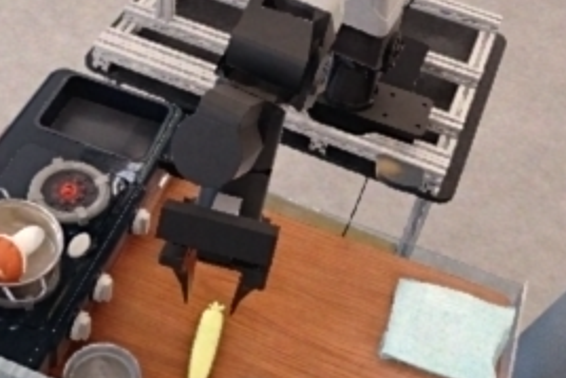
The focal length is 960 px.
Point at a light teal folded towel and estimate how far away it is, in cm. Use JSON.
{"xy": [448, 319], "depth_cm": 94.9}
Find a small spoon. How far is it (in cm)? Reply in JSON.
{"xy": [199, 368], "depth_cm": 88.2}
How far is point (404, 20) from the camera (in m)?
1.371
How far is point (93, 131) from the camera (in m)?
1.088
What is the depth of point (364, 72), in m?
1.095
